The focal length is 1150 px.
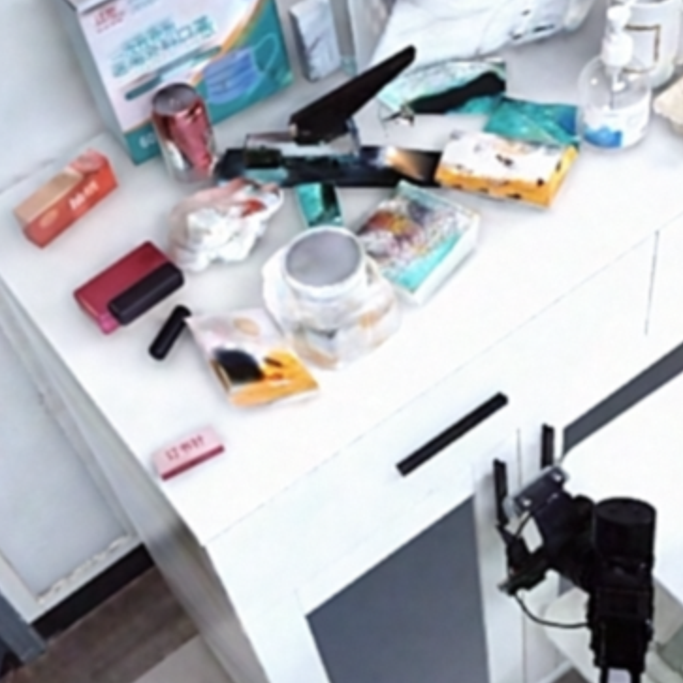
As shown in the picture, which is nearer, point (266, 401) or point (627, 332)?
point (266, 401)

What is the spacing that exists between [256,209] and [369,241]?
136 mm

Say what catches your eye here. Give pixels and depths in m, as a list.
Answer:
- cabinet door (396,678): 1.658 m
- small white box (309,47): 1.458 m
- white cabinet drawer (569,350): 1.342 m

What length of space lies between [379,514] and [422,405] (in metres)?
0.163

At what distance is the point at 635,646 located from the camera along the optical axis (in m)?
1.072

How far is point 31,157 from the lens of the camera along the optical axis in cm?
160.3

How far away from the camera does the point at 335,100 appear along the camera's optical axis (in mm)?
1291

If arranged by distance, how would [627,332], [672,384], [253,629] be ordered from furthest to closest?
[672,384] → [627,332] → [253,629]

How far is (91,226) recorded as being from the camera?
4.579ft

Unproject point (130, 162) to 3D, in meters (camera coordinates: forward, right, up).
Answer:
(1.457, -0.269, 0.228)

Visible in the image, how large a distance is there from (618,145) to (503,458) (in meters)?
0.387

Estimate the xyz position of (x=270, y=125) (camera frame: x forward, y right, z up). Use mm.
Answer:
(1462, -91, 274)

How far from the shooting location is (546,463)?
4.803 feet

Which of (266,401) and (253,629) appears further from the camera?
(253,629)

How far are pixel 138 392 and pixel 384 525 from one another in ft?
1.077

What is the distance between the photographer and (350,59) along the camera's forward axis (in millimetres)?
1513

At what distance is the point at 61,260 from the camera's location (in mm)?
1367

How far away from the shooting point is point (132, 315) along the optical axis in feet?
4.114
